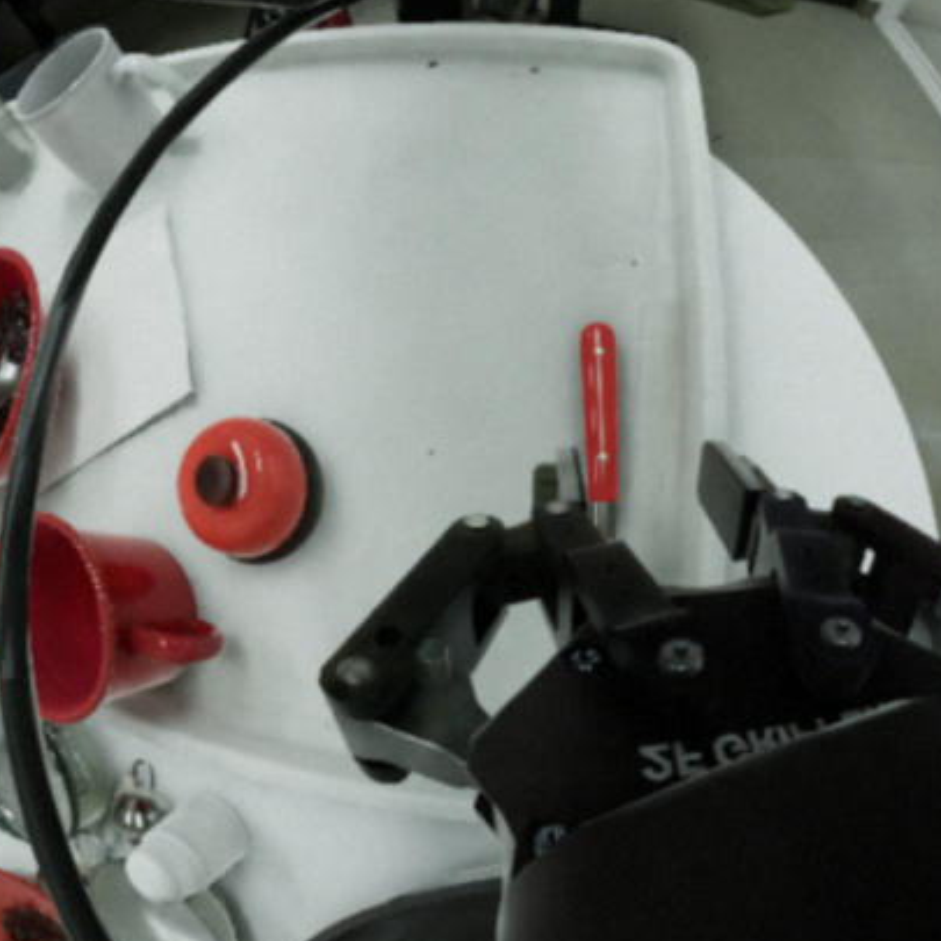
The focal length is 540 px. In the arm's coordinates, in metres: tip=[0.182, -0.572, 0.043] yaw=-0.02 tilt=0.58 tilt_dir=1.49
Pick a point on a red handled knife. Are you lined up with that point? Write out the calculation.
Red handled knife: pixel (595, 407)
Where the gripper would land: (603, 493)
Offset right in the picture: about -0.003 m
Offset up in the picture: about 0.039 m
Picture right, in the arm's axes = (cos(yaw), sin(yaw)) = (cos(-0.02), sin(-0.02)) = (1.000, -0.020)
Picture up, in the arm's axes = (-sin(yaw), cos(yaw)) = (0.020, 1.000)
Move = offset right * picture right + offset up * picture up = -0.003 * (1.000, -0.020) + 0.039 * (0.020, 1.000) = (-0.002, 0.039) m
New position = tip + move = (0.182, -0.572) + (-0.002, 0.039) = (0.180, -0.533) m
Distance to move = sqrt((-0.002)^2 + 0.039^2) = 0.039 m
Lined up (within 0.02 m)? 0.039 >= 0.02, so no
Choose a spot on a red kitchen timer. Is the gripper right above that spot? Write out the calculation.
Red kitchen timer: pixel (233, 484)
Where the gripper would land: (603, 493)
Offset right in the picture: about -0.156 m
Offset up in the picture: about -0.001 m
Picture right, in the arm's axes = (cos(yaw), sin(yaw)) = (cos(-0.02), sin(-0.02)) = (1.000, -0.020)
Picture up, in the arm's axes = (-sin(yaw), cos(yaw)) = (0.020, 1.000)
Move = offset right * picture right + offset up * picture up = -0.156 * (1.000, -0.020) + (-0.001) * (0.020, 1.000) = (-0.156, 0.002) m
New position = tip + move = (0.182, -0.572) + (-0.156, 0.002) = (0.026, -0.570) m
Distance to move = sqrt((-0.156)^2 + 0.002^2) = 0.156 m
Lined up (within 0.02 m)? 0.156 >= 0.02, so no
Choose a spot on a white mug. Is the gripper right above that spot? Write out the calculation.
White mug: pixel (84, 105)
Where the gripper would land: (603, 493)
Offset right in the picture: about -0.300 m
Offset up in the picture: about 0.211 m
Picture right, in the arm's axes = (cos(yaw), sin(yaw)) = (cos(-0.02), sin(-0.02)) = (1.000, -0.020)
Picture up, in the arm's axes = (-sin(yaw), cos(yaw)) = (0.020, 1.000)
Move = offset right * picture right + offset up * picture up = -0.300 * (1.000, -0.020) + 0.211 * (0.020, 1.000) = (-0.296, 0.217) m
New position = tip + move = (0.182, -0.572) + (-0.296, 0.217) = (-0.114, -0.355) m
Distance to move = sqrt((-0.296)^2 + 0.217^2) = 0.367 m
Lined up (within 0.02 m)? 0.367 >= 0.02, so no
